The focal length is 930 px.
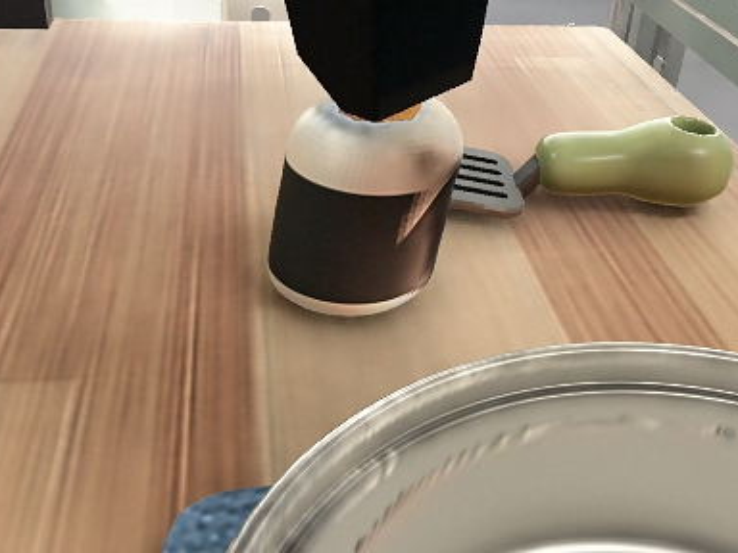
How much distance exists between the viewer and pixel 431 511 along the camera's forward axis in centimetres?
11.1

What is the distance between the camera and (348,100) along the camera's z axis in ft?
0.34

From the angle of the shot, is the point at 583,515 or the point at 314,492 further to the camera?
the point at 583,515

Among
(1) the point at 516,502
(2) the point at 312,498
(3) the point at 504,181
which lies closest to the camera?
(2) the point at 312,498

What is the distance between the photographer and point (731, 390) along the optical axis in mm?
112

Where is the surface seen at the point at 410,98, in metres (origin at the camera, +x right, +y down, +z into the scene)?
(0.005, -0.020, 0.106)

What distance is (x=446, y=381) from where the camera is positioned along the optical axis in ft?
0.34

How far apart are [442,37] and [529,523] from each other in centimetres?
6.2

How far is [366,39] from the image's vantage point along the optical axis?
96 mm

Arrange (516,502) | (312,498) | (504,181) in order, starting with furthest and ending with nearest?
(504,181), (516,502), (312,498)

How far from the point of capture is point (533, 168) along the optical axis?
0.22 meters

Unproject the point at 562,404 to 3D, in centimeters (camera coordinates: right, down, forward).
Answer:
(2.3, 1.5, 11.1)

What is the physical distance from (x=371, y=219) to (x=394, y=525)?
2.71 inches

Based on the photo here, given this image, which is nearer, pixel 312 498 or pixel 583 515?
pixel 312 498

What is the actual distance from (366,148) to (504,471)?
0.07 metres

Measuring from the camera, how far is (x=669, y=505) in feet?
0.40

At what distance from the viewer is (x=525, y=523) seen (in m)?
0.12

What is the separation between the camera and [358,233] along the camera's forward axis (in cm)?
16.5

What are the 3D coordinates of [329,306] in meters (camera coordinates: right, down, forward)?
(-0.007, 0.006, 0.173)

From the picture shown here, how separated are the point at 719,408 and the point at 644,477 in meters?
0.01

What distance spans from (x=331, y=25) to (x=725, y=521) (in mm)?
80

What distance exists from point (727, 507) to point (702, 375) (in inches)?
0.77

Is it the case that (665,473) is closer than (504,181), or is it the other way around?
(665,473)
